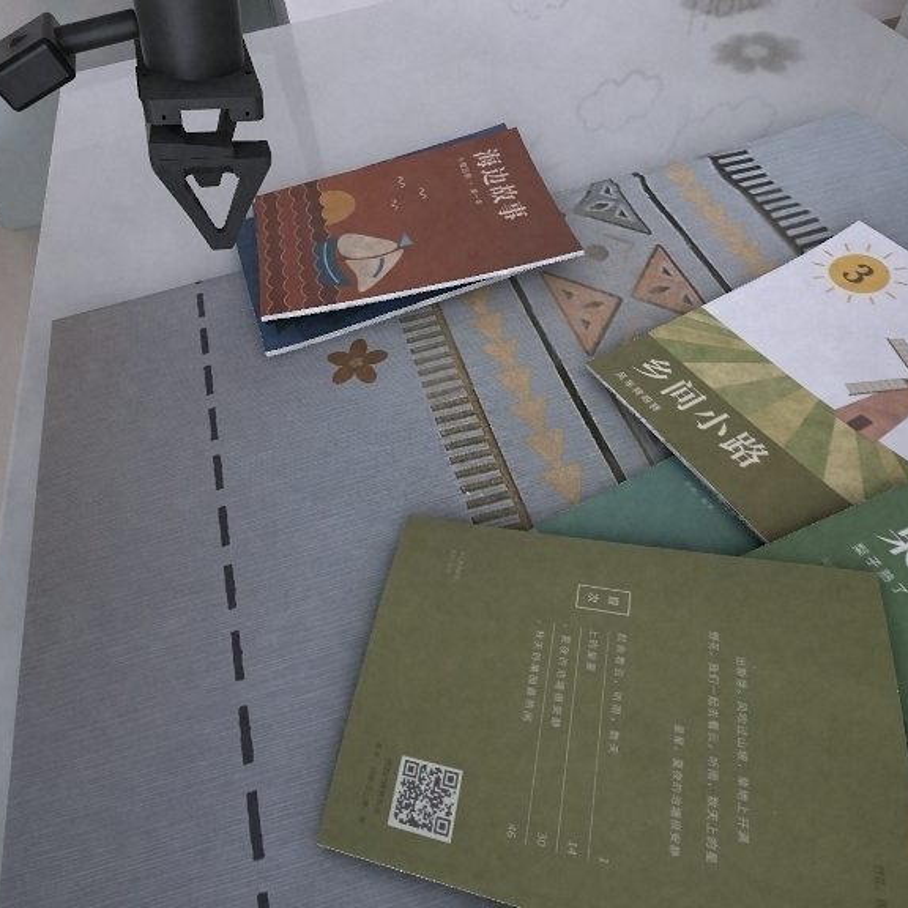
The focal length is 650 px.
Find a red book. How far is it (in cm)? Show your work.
Position in the image: (470, 216)
Endpoints: (258, 263), (548, 191)
Apparent span = √((548 - 258)² + (263 - 191)²) = 299 px
Actual span ≈ 22.6 cm
Depth = focal length × actual span / apparent span = 650 × 22.6 / 299 = 49.1 cm
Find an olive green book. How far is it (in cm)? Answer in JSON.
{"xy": [527, 751], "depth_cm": 28.6}
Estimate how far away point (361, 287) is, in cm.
45.7
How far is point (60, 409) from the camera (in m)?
0.463
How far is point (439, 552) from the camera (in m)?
0.352
